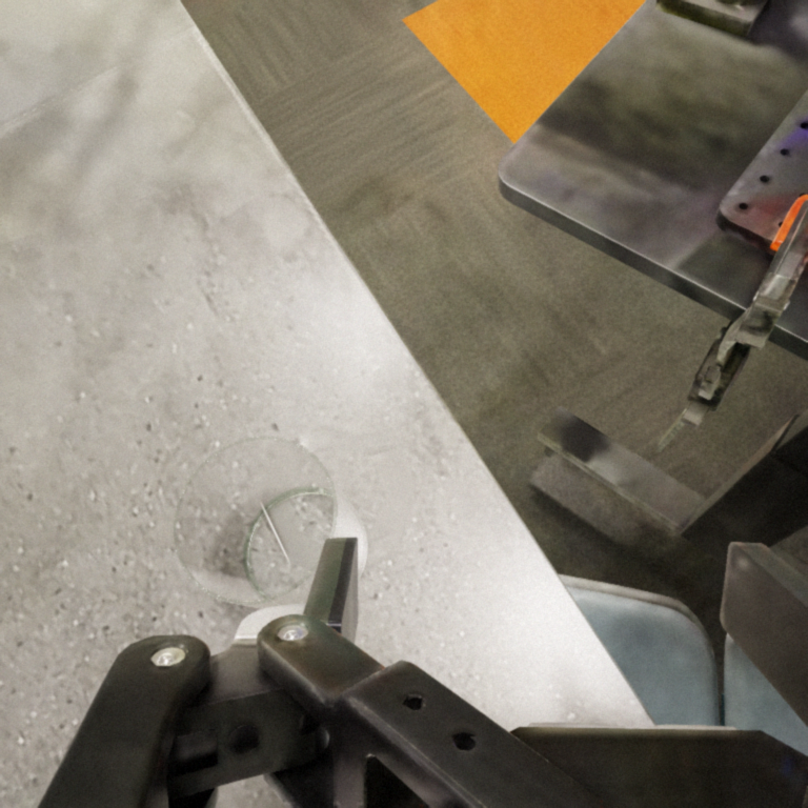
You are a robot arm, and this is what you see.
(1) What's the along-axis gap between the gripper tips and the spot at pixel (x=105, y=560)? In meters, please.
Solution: roughly 0.226 m
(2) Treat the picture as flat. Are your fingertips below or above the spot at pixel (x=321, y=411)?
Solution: below
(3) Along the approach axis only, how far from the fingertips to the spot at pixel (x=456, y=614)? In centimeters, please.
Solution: roughly 18.0 cm
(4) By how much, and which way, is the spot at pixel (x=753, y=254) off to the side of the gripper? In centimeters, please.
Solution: 18.2 cm to the right
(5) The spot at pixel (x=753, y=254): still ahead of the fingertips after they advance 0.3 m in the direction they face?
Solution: nope
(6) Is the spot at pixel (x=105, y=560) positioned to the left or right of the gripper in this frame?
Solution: left
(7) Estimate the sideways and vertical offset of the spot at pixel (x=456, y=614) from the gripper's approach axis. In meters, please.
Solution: 0.002 m to the left, 0.125 m down
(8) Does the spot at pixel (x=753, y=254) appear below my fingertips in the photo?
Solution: nope
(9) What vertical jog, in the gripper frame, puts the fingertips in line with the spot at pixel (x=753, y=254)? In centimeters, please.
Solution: 7.1 cm up
